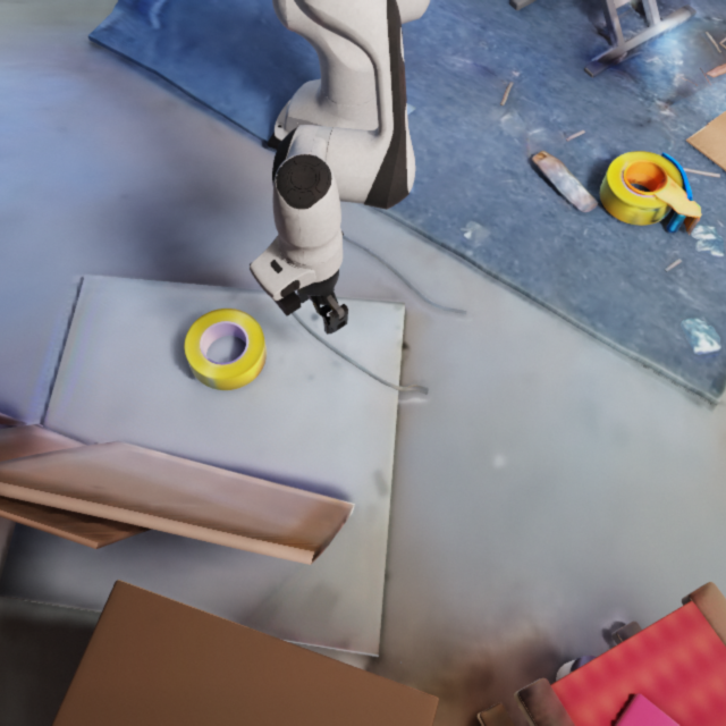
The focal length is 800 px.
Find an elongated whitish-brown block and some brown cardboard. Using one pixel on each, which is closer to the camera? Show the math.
Elongated whitish-brown block: pixel (545, 163), depth ~ 151.7 cm
Brown cardboard: pixel (220, 513), depth ~ 95.1 cm
Depths: 95.1 < 151.7
Answer: brown cardboard
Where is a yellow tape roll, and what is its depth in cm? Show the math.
Pixel: (195, 337)
Edge pixels: (213, 311), (238, 387)
Apparent size = sqrt((238 - 213)**2 + (387 - 311)**2) = 80 px
Physical size ~ 14.2 cm
Distance = focal length * physical size / apparent size = 800 * 14.2 / 80 = 142.0 cm
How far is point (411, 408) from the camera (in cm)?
134.5
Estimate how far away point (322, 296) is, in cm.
116.7
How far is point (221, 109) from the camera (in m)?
1.653
